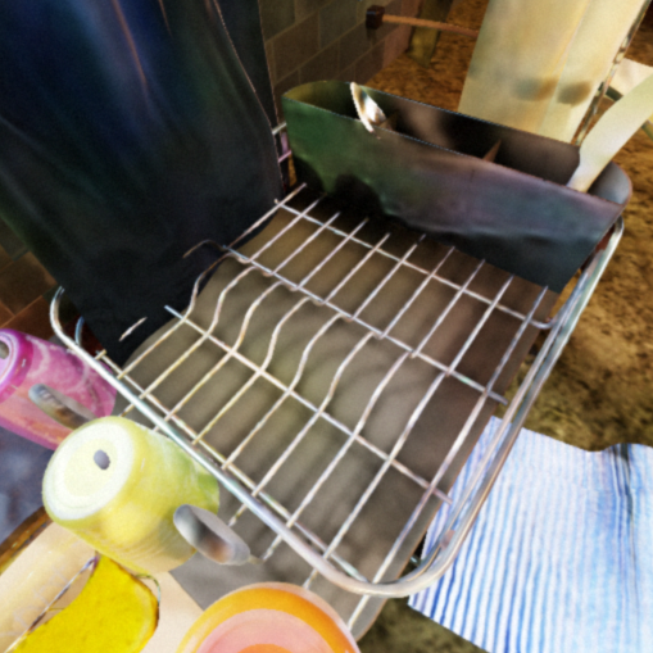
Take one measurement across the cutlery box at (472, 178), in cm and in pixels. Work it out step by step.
True size ≈ 30.1 cm
Edges: (281, 97), (604, 235)
Size in pixels = √((604 − 281)² + (235 − 97)²) = 351 px
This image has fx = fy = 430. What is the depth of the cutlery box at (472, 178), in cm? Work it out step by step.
Depth = focal length × true size ÷ size in pixels = 430 × 30.1 ÷ 351 = 36.9 cm
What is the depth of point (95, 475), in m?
0.216
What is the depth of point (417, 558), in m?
0.299
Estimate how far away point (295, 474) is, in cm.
32.6
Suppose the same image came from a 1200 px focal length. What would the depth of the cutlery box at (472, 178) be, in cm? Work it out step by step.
Depth = focal length × true size ÷ size in pixels = 1200 × 30.1 ÷ 351 = 102.9 cm
